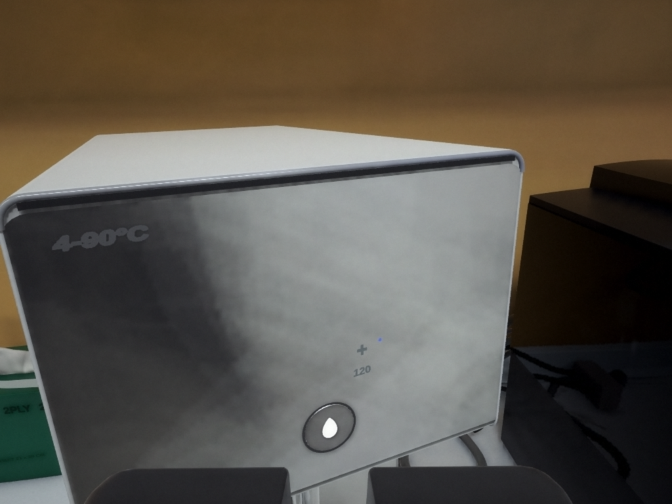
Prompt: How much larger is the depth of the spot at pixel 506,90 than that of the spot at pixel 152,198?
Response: It's 448 mm deeper.

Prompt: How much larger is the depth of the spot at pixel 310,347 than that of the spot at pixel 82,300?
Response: It's 34 mm deeper.

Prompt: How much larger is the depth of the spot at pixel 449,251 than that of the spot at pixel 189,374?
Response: It's 28 mm deeper.

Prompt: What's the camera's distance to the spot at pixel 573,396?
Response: About 400 mm from the camera.

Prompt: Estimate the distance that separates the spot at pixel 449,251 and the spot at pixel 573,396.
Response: It comes to 308 mm.

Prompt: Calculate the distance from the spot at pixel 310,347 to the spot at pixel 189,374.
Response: ~42 mm

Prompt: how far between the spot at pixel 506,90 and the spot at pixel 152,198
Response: Looks like 557 mm.

